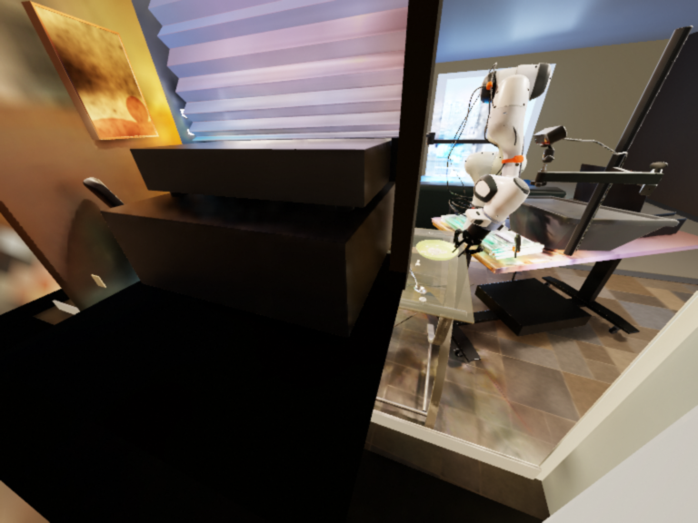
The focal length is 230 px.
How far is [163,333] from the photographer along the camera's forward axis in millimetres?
375

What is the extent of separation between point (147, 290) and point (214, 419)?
360mm

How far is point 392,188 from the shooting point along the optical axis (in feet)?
1.571

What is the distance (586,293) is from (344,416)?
227.0 centimetres

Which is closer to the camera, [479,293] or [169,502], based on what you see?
[169,502]

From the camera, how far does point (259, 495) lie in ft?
0.680

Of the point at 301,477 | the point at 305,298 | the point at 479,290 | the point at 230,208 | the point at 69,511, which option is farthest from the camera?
the point at 479,290

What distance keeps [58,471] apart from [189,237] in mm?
1576

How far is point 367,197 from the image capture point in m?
0.326

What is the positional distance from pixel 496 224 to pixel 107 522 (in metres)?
1.848

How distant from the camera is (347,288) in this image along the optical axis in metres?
0.290

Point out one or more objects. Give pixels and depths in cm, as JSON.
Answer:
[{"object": "green plate", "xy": [443, 244], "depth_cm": 114.5}]

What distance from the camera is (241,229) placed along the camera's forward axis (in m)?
0.299

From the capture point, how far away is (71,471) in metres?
1.024

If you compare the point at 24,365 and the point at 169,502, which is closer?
the point at 24,365

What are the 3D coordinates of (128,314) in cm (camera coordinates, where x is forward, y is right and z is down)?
(41.7, -39.4, 9.5)

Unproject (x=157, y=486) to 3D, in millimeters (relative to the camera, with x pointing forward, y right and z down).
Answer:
(974, -800, 941)

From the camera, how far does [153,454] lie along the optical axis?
23.6 centimetres
